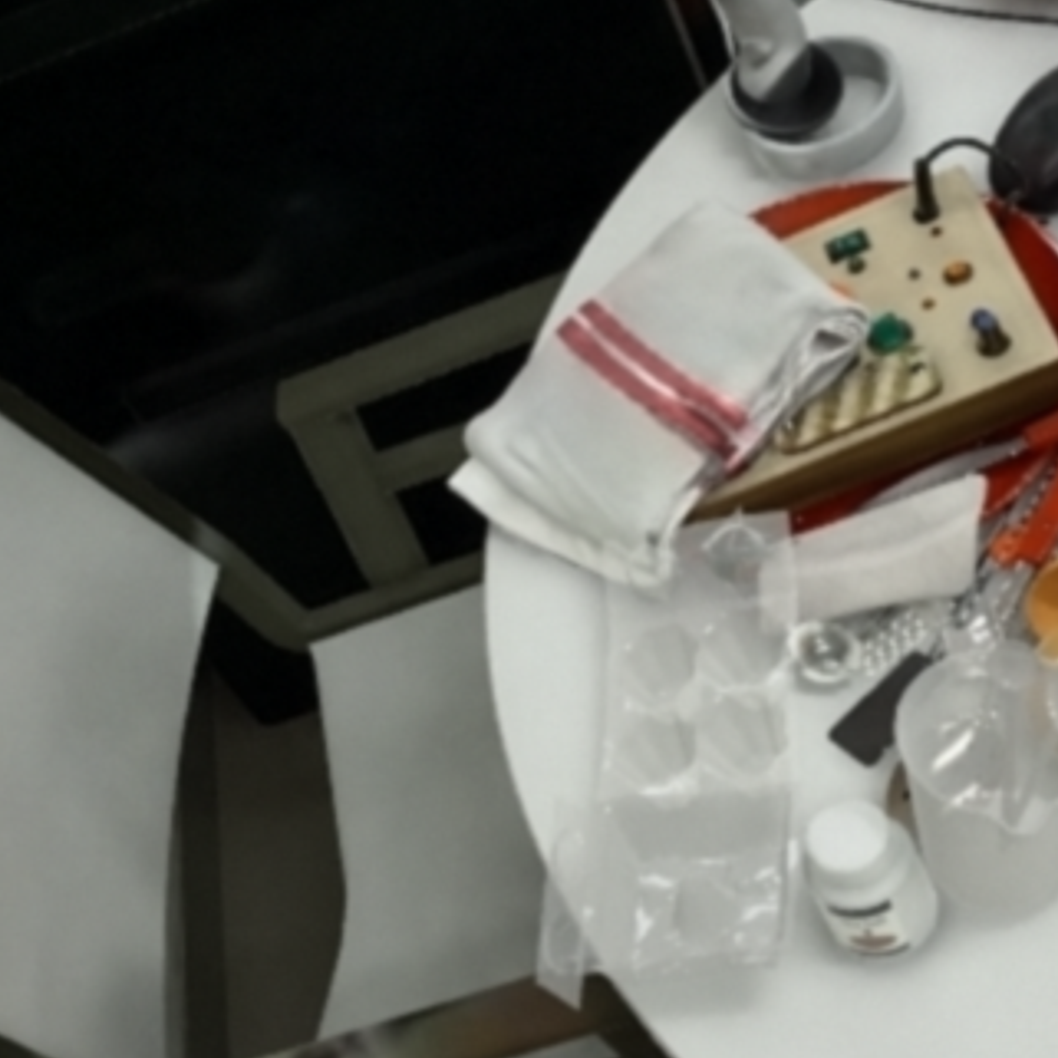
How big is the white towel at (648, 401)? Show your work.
Actual size ≈ 20.1 cm
Opposite edges: (517, 539), (791, 254)
Size in the image = sqrt((791 - 517)^2 + (539 - 254)^2) = 395 px
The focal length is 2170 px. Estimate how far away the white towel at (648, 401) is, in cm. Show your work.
Distance from the camera = focal length * actual size / size in the image = 2170 * 20.1 / 395 = 110.4 cm
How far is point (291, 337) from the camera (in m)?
1.682
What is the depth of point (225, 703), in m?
2.104
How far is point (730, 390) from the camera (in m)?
1.020
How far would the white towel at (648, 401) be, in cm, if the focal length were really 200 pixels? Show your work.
Distance from the camera = focal length * actual size / size in the image = 200 * 20.1 / 395 = 10.2 cm
